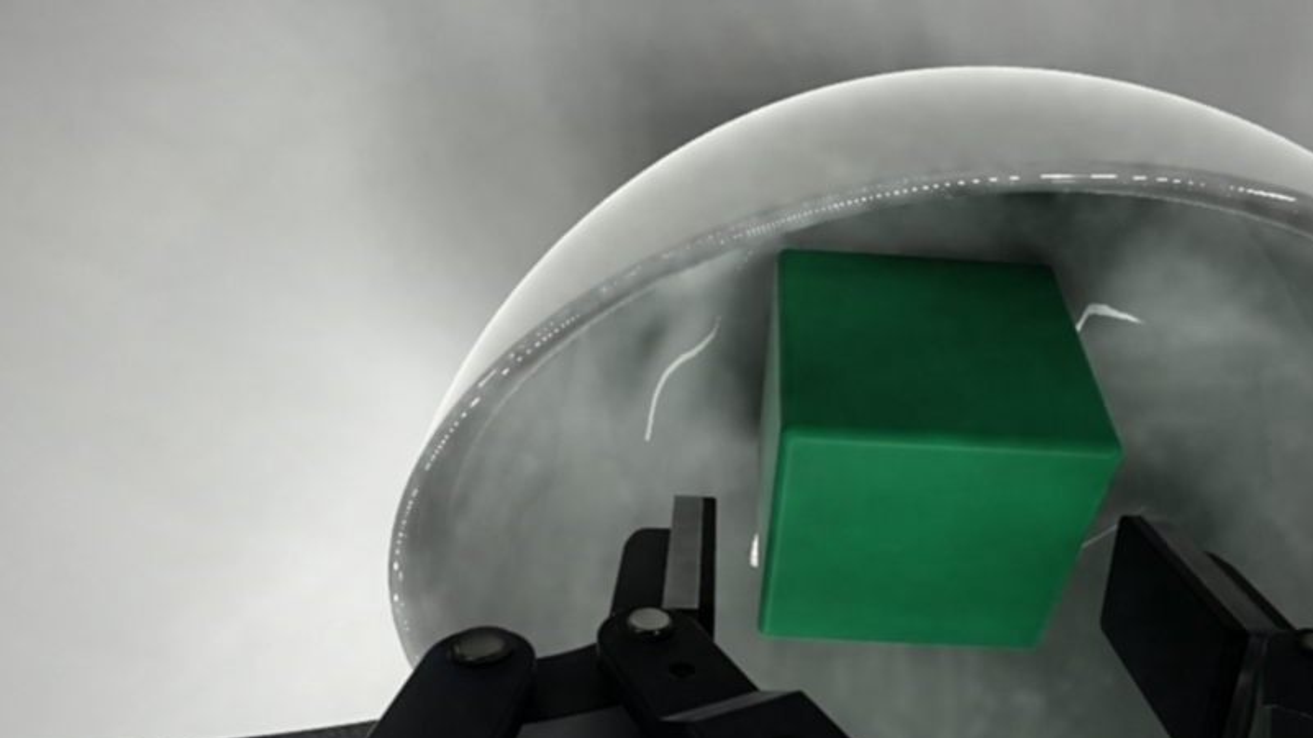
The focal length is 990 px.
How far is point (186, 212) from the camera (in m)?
0.183
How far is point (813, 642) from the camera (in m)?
0.216
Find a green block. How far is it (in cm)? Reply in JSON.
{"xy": [894, 397], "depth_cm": 14.7}
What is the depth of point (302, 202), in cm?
18.1
